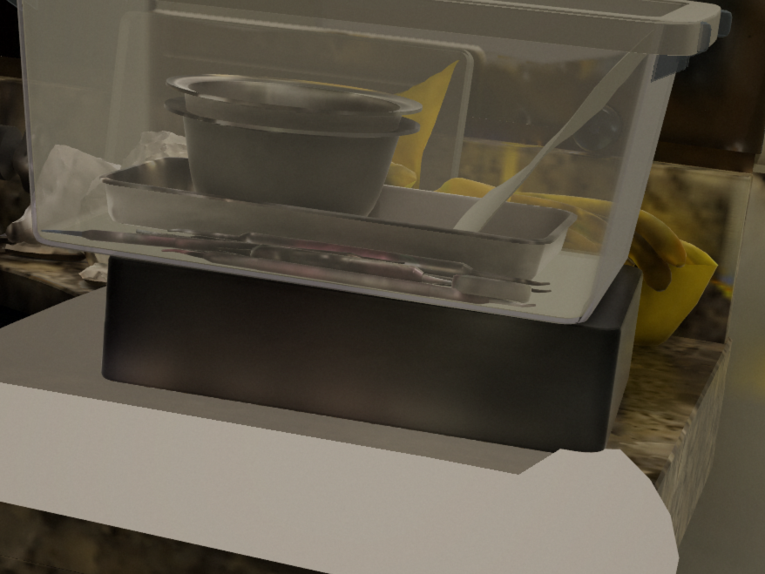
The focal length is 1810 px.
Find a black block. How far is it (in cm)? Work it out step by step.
Location: (390, 356)
Edges: (102, 349), (631, 359)
Apparent span = √((631 − 102)² + (359 − 349)²) = 529 px
Real span ≈ 20.9 cm
Depth = focal length × real span ÷ apparent span = 1810 × 20.9 ÷ 529 = 71.5 cm
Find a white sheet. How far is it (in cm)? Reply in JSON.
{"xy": [32, 455], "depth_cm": 63.3}
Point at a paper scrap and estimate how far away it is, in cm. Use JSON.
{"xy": [23, 246], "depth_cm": 95.5}
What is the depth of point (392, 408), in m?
0.704
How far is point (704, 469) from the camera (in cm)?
88.5
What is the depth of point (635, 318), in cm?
78.3
